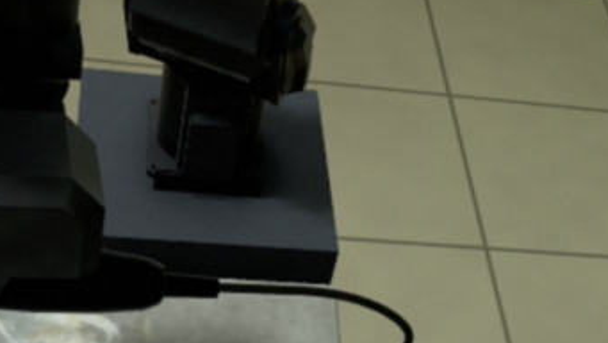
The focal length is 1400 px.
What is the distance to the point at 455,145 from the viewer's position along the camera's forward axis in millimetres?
2029

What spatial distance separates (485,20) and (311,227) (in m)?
1.574

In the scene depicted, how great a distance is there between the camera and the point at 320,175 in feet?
2.638

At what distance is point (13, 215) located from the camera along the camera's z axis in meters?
0.358

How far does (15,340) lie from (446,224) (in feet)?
4.150

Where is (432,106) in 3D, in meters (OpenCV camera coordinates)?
(0.191, -0.097, 2.090)

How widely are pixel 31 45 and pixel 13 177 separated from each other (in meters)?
0.064

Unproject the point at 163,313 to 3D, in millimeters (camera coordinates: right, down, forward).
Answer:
(-69, 70, 702)

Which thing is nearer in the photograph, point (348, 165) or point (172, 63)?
point (172, 63)

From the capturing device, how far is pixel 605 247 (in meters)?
1.916

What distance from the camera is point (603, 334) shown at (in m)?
1.785

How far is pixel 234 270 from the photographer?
2.503 feet

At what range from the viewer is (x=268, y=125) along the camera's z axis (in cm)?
83.0

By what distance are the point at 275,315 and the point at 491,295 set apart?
1124 mm

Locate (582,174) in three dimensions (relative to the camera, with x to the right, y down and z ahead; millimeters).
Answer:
(407, 3, 2030)

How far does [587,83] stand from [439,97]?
268mm

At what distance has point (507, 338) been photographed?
1.751 meters

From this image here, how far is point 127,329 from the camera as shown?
69.0cm

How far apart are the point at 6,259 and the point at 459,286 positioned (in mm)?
1474
